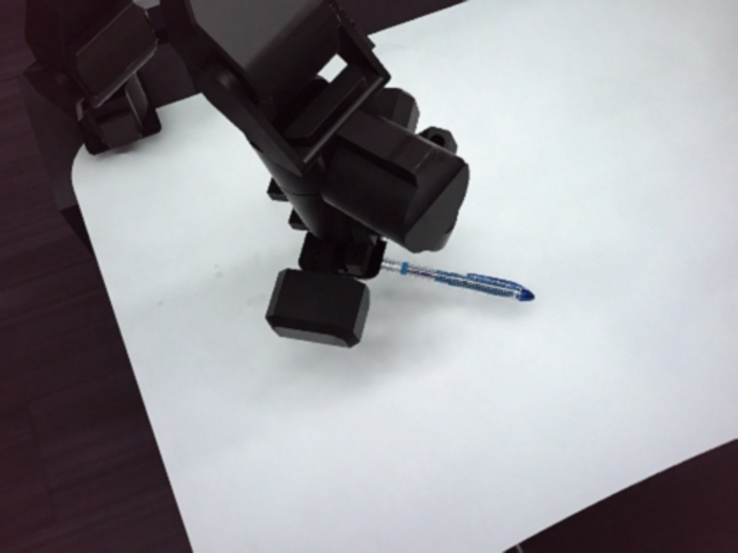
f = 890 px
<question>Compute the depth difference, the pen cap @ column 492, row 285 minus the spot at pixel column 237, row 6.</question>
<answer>9.4 inches</answer>
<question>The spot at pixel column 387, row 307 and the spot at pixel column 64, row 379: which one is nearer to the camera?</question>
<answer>The spot at pixel column 387, row 307</answer>
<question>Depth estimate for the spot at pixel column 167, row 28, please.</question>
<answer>17.8 inches</answer>
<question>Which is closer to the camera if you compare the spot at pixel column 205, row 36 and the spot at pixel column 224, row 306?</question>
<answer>The spot at pixel column 205, row 36</answer>
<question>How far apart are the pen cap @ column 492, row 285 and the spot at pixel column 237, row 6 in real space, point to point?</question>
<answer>12.4 inches</answer>
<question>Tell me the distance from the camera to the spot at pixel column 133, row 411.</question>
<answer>52.6 inches</answer>
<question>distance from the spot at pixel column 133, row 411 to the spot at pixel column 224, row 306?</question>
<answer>27.8 inches</answer>
